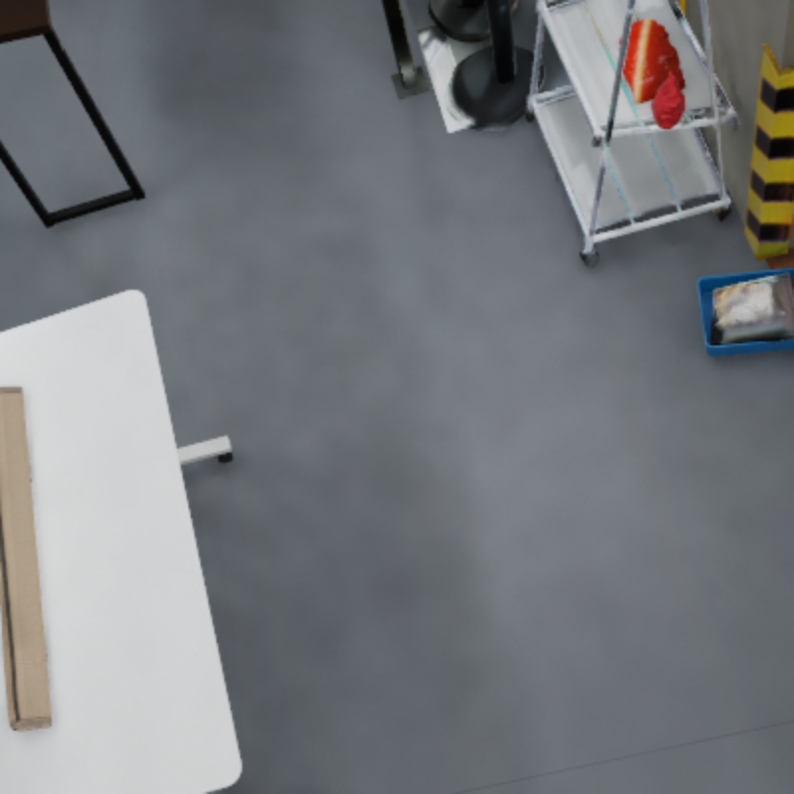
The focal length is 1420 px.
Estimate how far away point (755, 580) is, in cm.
347.5
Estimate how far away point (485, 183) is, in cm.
419.2
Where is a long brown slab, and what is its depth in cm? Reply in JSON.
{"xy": [2, 461], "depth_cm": 320.3}
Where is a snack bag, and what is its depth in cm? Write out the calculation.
Location: (667, 106)
Edges: (667, 77), (667, 129)
Size in pixels = 129 - 77 = 52 px
True size ≈ 12.5 cm
Depth = focal length × true size / size in pixels = 1420 × 12.5 / 52 = 341.3 cm
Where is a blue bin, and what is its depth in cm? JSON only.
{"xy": [717, 352], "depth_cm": 373.4}
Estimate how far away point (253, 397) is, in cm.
407.0
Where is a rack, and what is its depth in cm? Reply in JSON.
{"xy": [596, 128], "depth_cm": 361.7}
